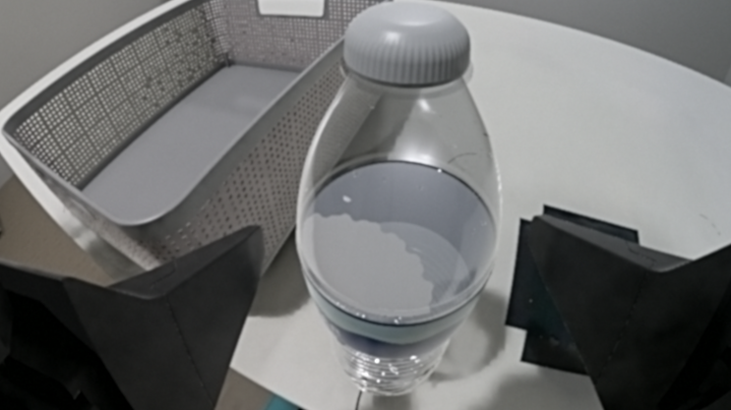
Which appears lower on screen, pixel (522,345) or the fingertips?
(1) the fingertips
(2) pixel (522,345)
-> (2) pixel (522,345)
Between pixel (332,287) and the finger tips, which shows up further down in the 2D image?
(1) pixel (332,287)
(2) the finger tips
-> (1) pixel (332,287)
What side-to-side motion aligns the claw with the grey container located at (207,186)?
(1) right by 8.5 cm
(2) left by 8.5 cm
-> (2) left by 8.5 cm
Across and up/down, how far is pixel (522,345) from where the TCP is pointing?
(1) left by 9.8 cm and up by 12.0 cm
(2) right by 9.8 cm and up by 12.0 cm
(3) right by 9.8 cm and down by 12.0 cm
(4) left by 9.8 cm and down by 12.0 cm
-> (3) right by 9.8 cm and down by 12.0 cm
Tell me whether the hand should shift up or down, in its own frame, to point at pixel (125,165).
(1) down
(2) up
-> (1) down
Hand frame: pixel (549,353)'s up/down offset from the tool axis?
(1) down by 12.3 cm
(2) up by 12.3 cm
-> (1) down by 12.3 cm
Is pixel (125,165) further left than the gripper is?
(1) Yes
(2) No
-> (1) Yes
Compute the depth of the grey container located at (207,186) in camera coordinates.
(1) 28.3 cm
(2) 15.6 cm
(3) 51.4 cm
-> (2) 15.6 cm
